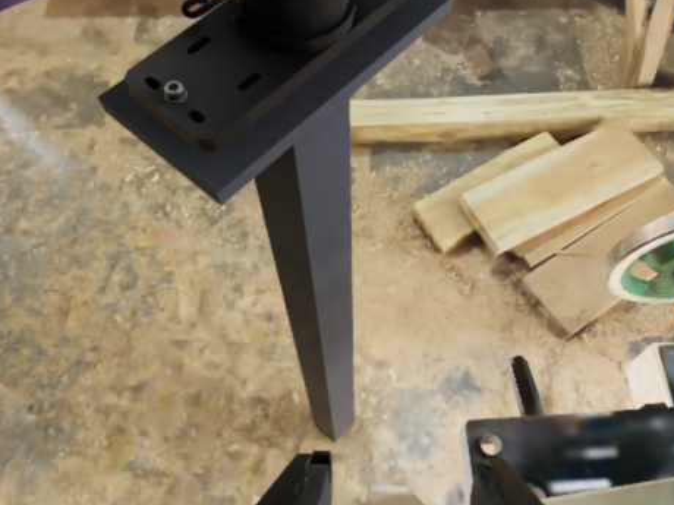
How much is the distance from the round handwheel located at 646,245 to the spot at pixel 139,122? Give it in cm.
44.7cm

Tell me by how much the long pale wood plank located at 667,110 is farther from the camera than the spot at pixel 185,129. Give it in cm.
115.2cm

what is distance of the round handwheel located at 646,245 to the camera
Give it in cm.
56.6cm

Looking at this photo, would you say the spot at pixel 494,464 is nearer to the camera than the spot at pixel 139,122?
yes

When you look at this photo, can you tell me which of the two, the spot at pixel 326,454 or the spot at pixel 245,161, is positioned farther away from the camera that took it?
the spot at pixel 245,161

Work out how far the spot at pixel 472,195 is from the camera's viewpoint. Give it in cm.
137.5cm

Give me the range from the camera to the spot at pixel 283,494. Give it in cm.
7.9cm

